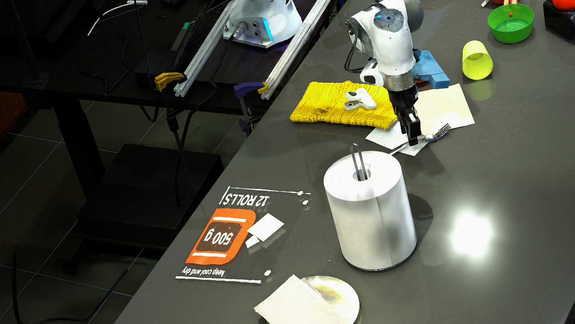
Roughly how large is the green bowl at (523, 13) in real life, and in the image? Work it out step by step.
True size ≈ 11.9 cm
Opposite edges: (487, 23), (533, 23)
Size in the image = 533 - 487 = 46 px
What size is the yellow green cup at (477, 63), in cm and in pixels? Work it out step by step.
True size ≈ 10.0 cm
Opposite edges: (477, 41), (477, 79)
Size in the image = 79 - 41 = 38 px
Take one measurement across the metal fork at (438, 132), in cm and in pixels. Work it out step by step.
True size ≈ 7.2 cm
Opposite edges: (423, 141), (450, 126)
Size in the image = √((450 - 423)² + (141 - 126)²) = 31 px
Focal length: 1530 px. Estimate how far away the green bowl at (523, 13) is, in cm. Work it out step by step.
Depth = focal length × true size / size in the image = 1530 × 11.9 / 46 = 395.8 cm
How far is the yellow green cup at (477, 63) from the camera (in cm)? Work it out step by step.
Depth = focal length × true size / size in the image = 1530 × 10.0 / 38 = 402.6 cm
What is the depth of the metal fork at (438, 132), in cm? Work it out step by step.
Depth = focal length × true size / size in the image = 1530 × 7.2 / 31 = 355.4 cm
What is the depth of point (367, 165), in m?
3.318
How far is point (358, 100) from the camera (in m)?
3.774
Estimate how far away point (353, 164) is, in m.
3.329
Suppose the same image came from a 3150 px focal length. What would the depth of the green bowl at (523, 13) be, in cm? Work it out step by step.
Depth = focal length × true size / size in the image = 3150 × 11.9 / 46 = 814.9 cm
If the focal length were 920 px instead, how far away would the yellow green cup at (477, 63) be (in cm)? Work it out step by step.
Depth = focal length × true size / size in the image = 920 × 10.0 / 38 = 242.1 cm
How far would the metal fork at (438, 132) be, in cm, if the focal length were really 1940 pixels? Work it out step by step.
Depth = focal length × true size / size in the image = 1940 × 7.2 / 31 = 450.6 cm
